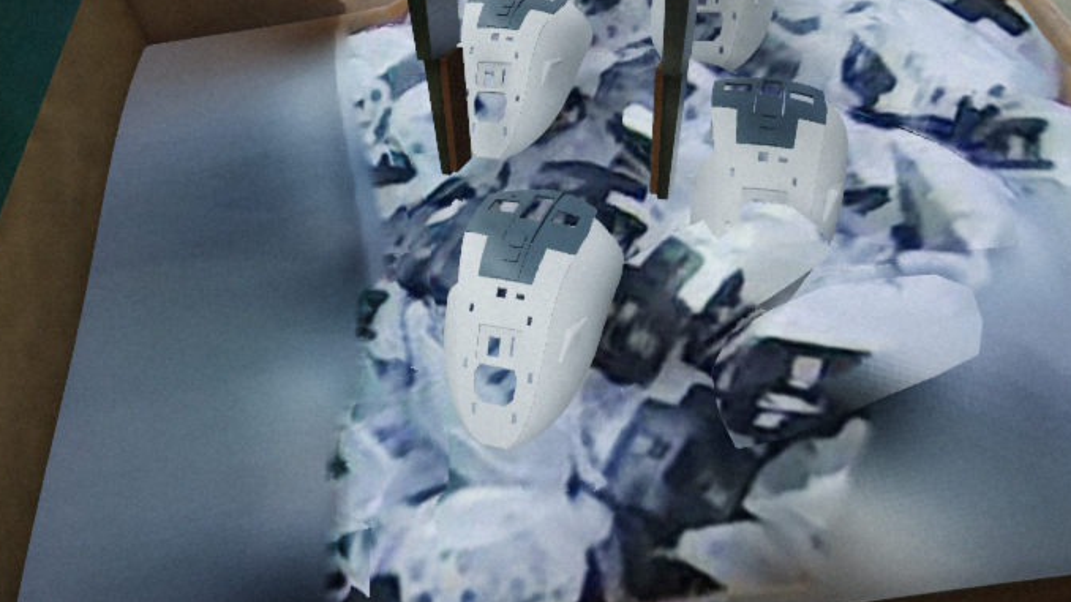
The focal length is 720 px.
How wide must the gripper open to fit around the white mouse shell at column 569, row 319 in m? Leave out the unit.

0.065

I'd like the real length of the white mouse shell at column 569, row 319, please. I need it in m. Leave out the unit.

0.115

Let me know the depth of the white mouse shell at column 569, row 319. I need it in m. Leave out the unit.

0.282

